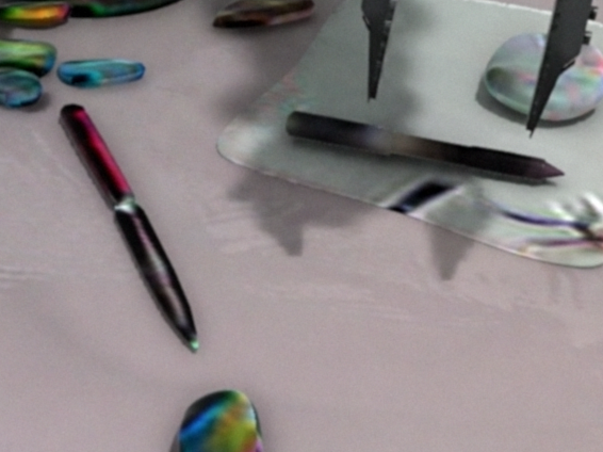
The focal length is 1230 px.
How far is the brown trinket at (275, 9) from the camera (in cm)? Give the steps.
Physical size ~ 5.8 cm
Opposite edges: (216, 14), (314, 6)
Size in pixels = sqrt((314 - 216)**2 + (14 - 6)**2) = 98 px
Depth = focal length * physical size / size in pixels = 1230 * 5.8 / 98 = 72.8 cm
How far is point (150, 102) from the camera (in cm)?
65.0
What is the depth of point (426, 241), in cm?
56.2
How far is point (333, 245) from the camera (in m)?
0.557
